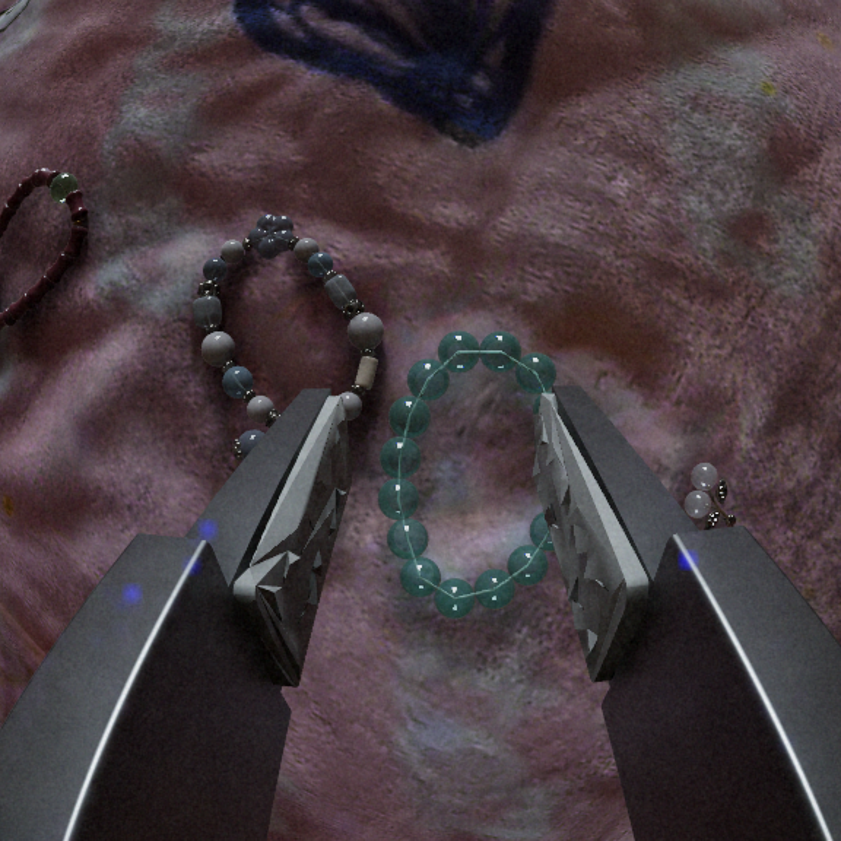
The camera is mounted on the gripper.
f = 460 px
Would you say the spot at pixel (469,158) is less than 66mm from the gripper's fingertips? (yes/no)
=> No.
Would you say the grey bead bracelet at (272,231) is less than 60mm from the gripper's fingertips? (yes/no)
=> No.
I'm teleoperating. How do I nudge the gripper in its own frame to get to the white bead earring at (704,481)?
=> 72mm right / 34mm down / 33mm forward.
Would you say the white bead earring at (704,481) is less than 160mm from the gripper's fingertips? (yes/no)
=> Yes.
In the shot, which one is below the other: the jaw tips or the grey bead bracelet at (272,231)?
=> The jaw tips.
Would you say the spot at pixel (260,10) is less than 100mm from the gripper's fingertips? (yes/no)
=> No.
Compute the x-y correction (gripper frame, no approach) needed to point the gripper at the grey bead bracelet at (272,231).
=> 49mm left / 30mm up.
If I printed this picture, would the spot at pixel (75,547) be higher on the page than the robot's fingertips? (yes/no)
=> No.
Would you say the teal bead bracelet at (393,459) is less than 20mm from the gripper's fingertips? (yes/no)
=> No.
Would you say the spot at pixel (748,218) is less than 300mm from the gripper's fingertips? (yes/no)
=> Yes.
